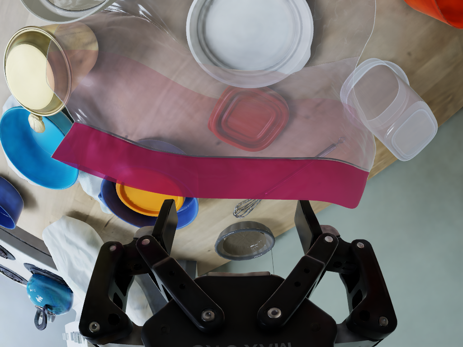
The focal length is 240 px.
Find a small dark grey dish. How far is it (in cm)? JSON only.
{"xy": [255, 244], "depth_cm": 37.4}
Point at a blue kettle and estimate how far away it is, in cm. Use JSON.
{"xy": [36, 286], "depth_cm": 54.3}
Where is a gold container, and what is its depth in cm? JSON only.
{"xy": [49, 30], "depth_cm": 10.6}
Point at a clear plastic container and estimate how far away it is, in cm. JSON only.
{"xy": [369, 84], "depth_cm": 16.7}
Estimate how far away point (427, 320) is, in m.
0.15
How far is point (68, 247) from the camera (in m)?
0.31
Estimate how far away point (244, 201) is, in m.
0.31
